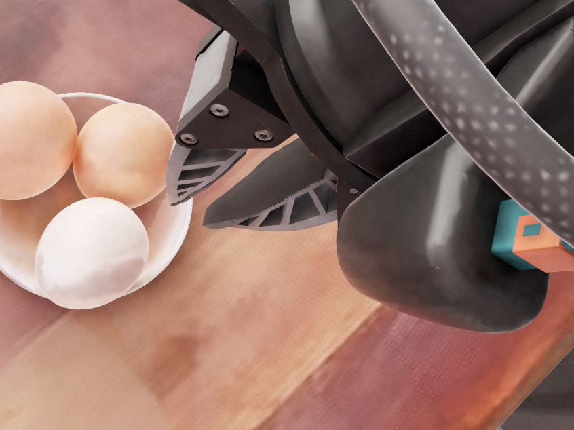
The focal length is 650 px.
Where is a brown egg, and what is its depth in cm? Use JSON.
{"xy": [31, 144], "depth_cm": 27.2}
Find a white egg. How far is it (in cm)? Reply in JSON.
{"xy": [89, 258], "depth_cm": 27.3}
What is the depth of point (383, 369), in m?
0.36
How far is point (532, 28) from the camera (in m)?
0.12
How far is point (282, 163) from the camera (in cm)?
23.4
